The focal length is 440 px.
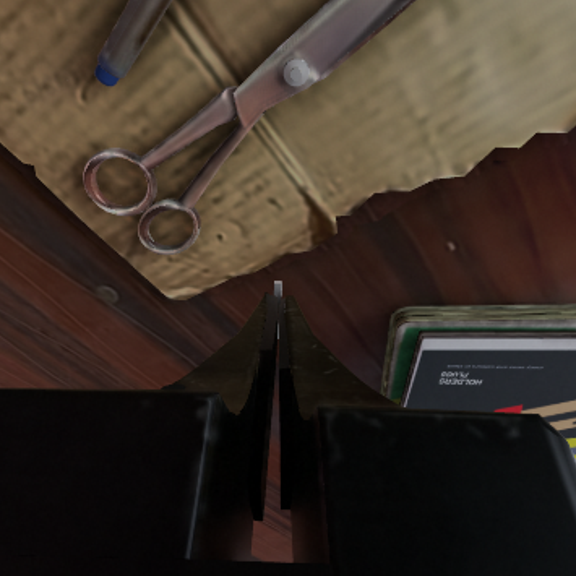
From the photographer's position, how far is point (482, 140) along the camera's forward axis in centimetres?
15.9

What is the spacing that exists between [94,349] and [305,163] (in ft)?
0.513

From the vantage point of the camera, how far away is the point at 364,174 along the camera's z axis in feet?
0.548

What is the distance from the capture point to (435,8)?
133mm

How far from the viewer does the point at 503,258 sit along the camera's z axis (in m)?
0.198

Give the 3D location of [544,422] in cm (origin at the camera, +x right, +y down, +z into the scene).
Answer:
(2.1, 1.1, 3.6)

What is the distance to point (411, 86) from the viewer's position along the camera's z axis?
0.482 ft

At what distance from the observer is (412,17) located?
0.440 ft

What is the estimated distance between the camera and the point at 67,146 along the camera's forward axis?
16.0 centimetres

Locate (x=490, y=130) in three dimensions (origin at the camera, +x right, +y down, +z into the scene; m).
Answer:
(0.072, -0.056, 0.156)

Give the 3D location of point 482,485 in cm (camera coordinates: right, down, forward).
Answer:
(1.4, 1.5, 3.2)

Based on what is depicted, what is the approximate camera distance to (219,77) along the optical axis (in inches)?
5.70

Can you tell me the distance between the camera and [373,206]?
181 millimetres

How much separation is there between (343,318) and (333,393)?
0.484 feet
